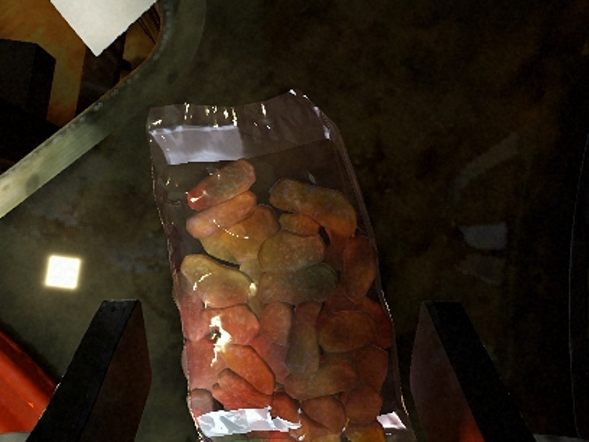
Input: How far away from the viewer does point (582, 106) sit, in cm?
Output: ~20.4 centimetres
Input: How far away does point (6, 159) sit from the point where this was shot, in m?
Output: ~0.631 metres
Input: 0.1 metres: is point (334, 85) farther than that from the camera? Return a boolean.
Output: true
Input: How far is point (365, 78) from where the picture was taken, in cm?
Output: ~20.0 centimetres
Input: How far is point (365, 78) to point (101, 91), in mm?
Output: ~910 millimetres
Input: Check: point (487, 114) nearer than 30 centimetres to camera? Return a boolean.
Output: true
